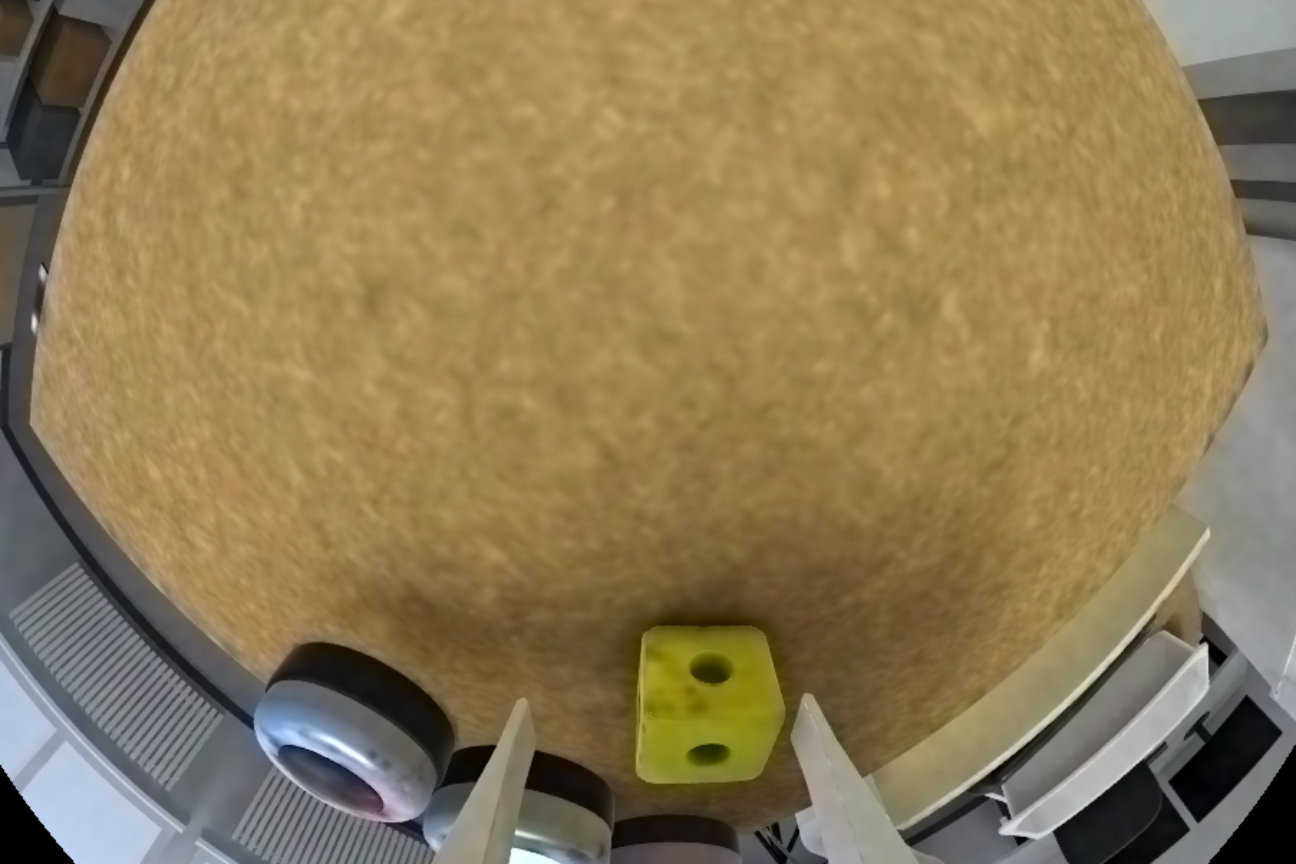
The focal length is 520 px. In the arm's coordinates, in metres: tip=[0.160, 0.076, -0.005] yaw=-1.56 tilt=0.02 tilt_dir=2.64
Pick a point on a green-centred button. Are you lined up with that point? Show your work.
Green-centred button: at (714, 846)
Spot straight below the gripper: (662, 640)
Offset right in the picture: about 0.025 m
Offset up in the picture: about -0.127 m
Picture right, in the arm's axes = (cos(yaw), sin(yaw)) = (cos(-1.56), sin(-1.56)) = (0.011, -1.000)
Picture up, in the arm's axes = (-sin(yaw), cos(yaw)) = (1.000, 0.011)
Move = offset right * picture right + offset up * picture up = 0.025 * (0.011, -1.000) + (-0.127) * (1.000, 0.011) = (-0.127, -0.026) m
Goal = tip + move = (0.160, 0.076) + (-0.127, -0.026) = (0.033, 0.050) m
Distance to move = sqrt((-0.127)^2 + (-0.026)^2) = 0.130 m
Lined up (within 0.02 m)? 0.130 >= 0.02, so no
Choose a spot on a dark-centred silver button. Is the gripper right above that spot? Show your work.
Dark-centred silver button: at (411, 728)
Spot straight below the gripper: (662, 640)
Offset right in the picture: about -0.079 m
Offset up in the picture: about -0.034 m
Picture right, in the arm's axes = (cos(yaw), sin(yaw)) = (cos(-1.56), sin(-1.56)) = (0.011, -1.000)
Picture up, in the arm's axes = (-sin(yaw), cos(yaw)) = (1.000, 0.011)
Move = offset right * picture right + offset up * picture up = -0.079 * (0.011, -1.000) + (-0.034) * (1.000, 0.011) = (-0.035, 0.079) m
Goal = tip + move = (0.160, 0.076) + (-0.035, 0.079) = (0.125, 0.155) m
Distance to move = sqrt((-0.035)^2 + 0.079^2) = 0.086 m
Lined up (within 0.02 m)? 0.086 >= 0.02, so no
